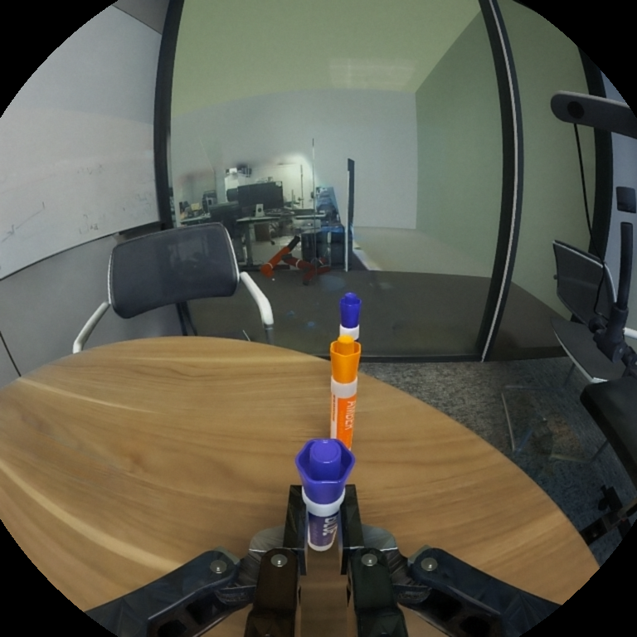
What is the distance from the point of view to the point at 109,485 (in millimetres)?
148

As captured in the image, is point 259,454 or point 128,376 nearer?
point 259,454

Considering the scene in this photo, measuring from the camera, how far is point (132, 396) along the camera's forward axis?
10.27 inches

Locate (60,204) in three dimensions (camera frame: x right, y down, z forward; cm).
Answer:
(-92.7, -40.9, 53.0)

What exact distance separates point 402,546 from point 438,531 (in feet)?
0.10

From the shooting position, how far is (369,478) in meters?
0.18

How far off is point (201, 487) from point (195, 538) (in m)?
0.05

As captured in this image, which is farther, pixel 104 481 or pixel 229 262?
pixel 229 262

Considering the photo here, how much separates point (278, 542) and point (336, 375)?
10.4 centimetres

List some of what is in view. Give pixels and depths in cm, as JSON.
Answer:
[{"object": "orange marker", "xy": [339, 423], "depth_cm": 17.5}]

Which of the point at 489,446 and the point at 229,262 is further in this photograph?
the point at 229,262

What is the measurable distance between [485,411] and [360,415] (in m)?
1.21

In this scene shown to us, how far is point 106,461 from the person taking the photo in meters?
0.17

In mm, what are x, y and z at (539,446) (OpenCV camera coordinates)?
(1044, 605, 800)

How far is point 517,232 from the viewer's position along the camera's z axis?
106.9 cm

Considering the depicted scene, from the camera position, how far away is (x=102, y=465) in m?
0.17

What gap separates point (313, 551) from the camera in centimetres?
12.8

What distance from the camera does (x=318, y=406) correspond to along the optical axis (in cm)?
26.4
